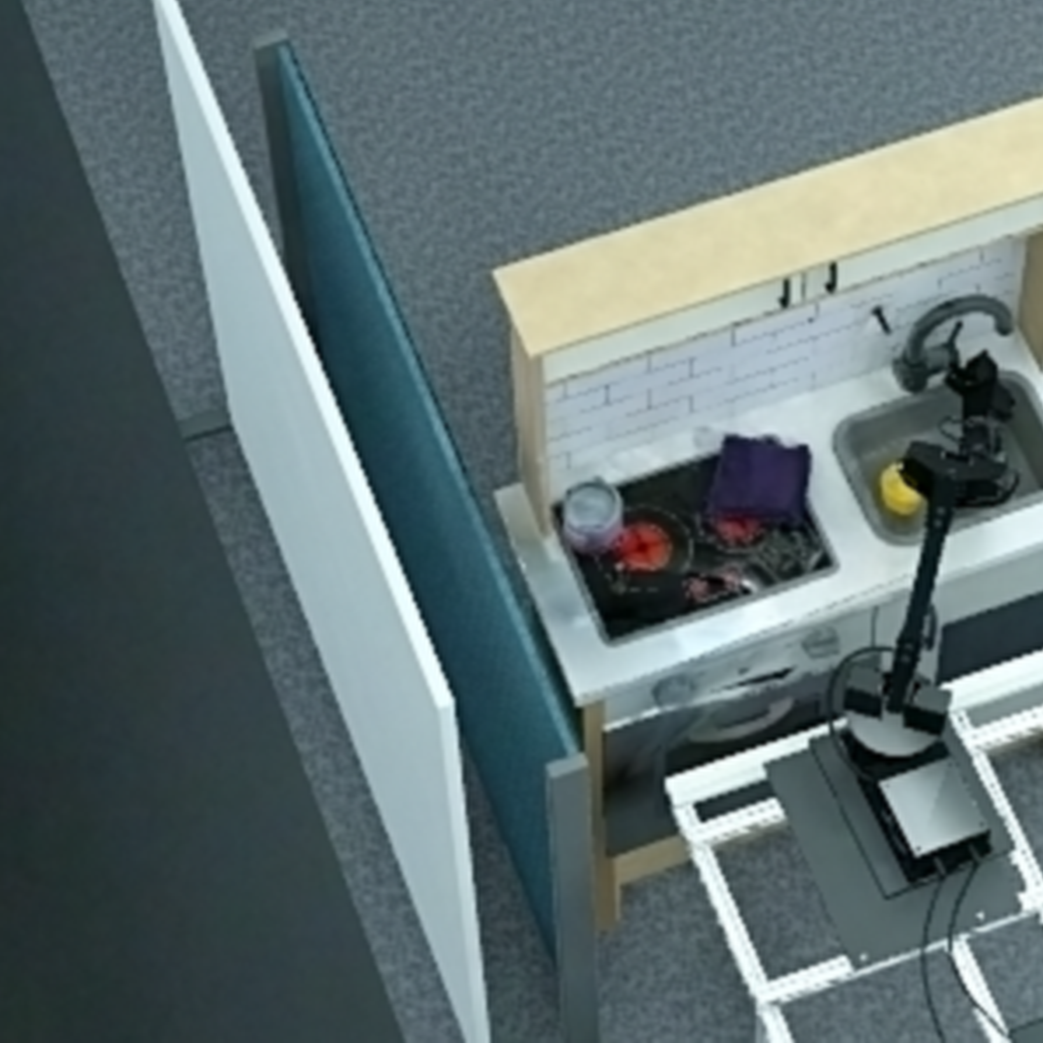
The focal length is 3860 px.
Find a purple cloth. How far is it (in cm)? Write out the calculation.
Pixel: (750, 477)
Opposite edges: (714, 474), (808, 488)
Size in pixels = √((808 - 714)² + (488 - 474)²) = 95 px
Physical size ≈ 10.4 cm
Distance from the camera = focal length × physical size / size in pixels = 3860 × 10.4 / 95 = 422.6 cm
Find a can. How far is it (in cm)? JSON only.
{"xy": [600, 533], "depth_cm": 418.3}
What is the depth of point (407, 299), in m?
5.167
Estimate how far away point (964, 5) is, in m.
5.417
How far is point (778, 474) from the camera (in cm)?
425.4
